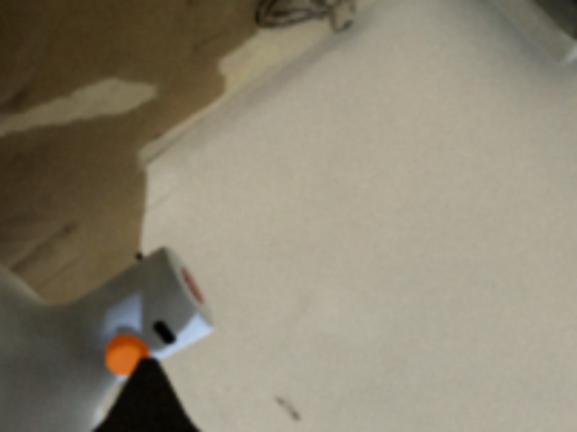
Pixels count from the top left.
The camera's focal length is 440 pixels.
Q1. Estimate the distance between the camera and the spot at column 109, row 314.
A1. approximately 0.108 m

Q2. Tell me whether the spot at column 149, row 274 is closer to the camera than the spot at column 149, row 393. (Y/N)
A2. N

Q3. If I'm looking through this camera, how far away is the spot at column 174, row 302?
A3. approximately 0.109 m

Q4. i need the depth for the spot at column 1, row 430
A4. approximately 0.086 m

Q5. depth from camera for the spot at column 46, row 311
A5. approximately 0.111 m

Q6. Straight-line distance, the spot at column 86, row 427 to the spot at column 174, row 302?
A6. approximately 0.048 m

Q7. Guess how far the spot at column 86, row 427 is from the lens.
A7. approximately 0.110 m

